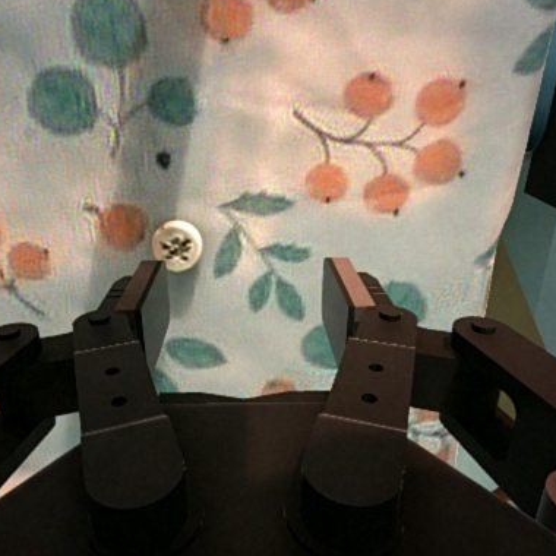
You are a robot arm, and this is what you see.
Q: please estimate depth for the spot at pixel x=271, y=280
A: Roughly 26.4 centimeters
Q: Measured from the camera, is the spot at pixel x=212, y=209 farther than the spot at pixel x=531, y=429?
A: Yep
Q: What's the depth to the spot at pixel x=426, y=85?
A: Roughly 22.9 centimeters
